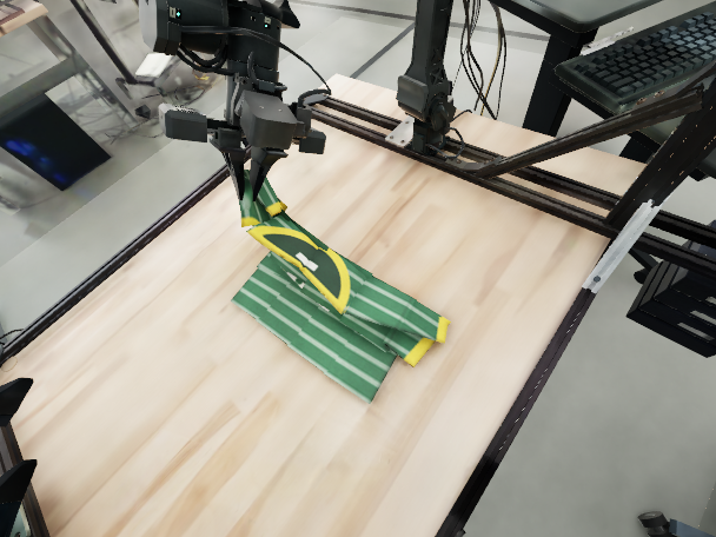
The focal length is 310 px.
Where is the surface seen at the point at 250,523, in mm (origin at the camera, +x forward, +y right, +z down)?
(396, -136, 320)

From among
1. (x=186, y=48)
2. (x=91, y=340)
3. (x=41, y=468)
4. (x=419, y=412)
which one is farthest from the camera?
(x=91, y=340)

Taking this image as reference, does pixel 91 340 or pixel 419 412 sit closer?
pixel 419 412

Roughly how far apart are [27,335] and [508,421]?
0.84m

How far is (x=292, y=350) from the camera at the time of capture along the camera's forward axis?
499mm

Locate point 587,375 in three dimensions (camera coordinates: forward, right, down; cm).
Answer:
(118.5, 84.5, 39.3)

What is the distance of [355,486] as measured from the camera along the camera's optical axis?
397 millimetres

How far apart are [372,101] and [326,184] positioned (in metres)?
0.29

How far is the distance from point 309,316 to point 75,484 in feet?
1.35

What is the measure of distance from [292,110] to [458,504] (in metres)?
0.49

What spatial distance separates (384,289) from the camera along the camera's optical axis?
46.8 centimetres

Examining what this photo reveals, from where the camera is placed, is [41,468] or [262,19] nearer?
[262,19]

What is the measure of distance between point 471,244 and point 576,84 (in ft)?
1.30

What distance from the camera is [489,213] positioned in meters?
0.56

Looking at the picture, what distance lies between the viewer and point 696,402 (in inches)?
43.05

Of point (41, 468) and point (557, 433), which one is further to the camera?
point (557, 433)

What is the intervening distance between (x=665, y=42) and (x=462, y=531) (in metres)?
0.88

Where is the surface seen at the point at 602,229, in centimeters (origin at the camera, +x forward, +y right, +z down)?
(49.7, 38.0, -6.2)

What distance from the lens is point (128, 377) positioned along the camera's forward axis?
0.52m

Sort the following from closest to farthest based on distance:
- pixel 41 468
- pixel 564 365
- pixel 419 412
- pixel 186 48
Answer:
pixel 186 48 → pixel 419 412 → pixel 41 468 → pixel 564 365

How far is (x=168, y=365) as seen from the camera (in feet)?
1.71

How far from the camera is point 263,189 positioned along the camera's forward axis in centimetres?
46.6

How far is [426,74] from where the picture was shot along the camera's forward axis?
50.1 cm
